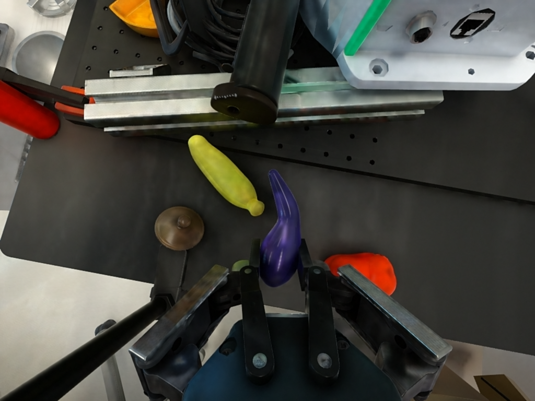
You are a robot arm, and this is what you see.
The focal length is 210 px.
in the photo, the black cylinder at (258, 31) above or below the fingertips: Above
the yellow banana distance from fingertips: 8.7 centimetres
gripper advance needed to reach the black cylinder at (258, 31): 4.0 centimetres
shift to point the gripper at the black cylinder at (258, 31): Left: 1.6 centimetres, then up: 16.3 centimetres
